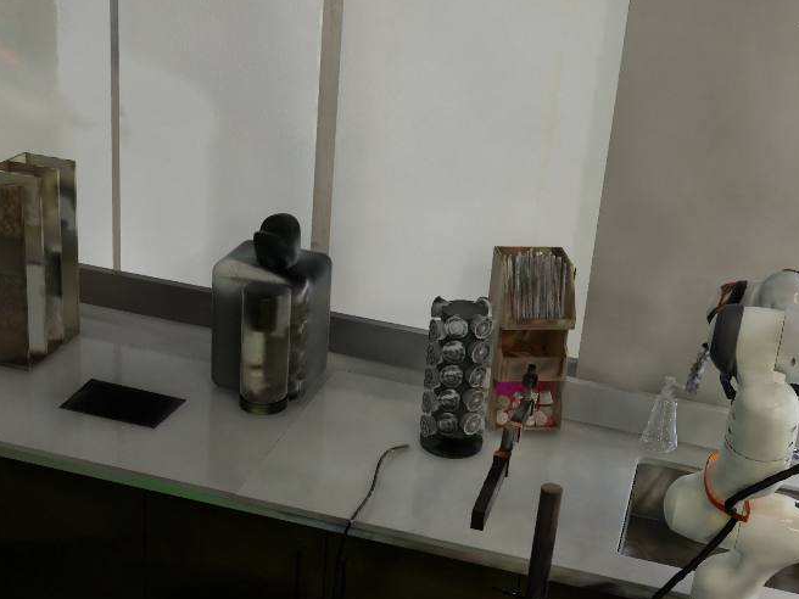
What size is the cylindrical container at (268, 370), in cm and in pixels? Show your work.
True size: about 28.5 cm
Opposite edges: (263, 403), (267, 283)
Size in the image = sqrt((267 - 263)^2 + (403 - 283)^2) = 120 px
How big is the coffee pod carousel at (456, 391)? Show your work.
True size: about 36.2 cm
Opposite edges: (450, 458), (465, 299)
Size in the image = sqrt((465 - 450)^2 + (458 - 299)^2) = 160 px
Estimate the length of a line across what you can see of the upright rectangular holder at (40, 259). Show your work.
True size: about 53.0 cm
Opposite edges: (20, 153), (26, 371)
Size in the image = sqrt((26 - 20)^2 + (371 - 153)^2) = 218 px
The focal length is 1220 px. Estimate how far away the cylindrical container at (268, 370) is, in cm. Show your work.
Depth = focal length * true size / size in the image = 1220 * 28.5 / 120 = 289.8 cm
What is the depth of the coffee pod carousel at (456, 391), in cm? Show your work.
Depth = focal length * true size / size in the image = 1220 * 36.2 / 160 = 276.0 cm
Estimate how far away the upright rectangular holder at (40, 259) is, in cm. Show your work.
Depth = focal length * true size / size in the image = 1220 * 53.0 / 218 = 296.6 cm
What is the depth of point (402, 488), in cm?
261.5
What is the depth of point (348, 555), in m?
2.551
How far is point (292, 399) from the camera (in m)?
2.904
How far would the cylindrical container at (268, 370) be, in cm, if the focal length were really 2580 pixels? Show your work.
Depth = focal length * true size / size in the image = 2580 * 28.5 / 120 = 612.8 cm
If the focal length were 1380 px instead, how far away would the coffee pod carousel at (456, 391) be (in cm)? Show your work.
Depth = focal length * true size / size in the image = 1380 * 36.2 / 160 = 312.2 cm
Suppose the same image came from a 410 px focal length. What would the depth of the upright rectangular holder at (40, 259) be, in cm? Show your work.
Depth = focal length * true size / size in the image = 410 * 53.0 / 218 = 99.7 cm
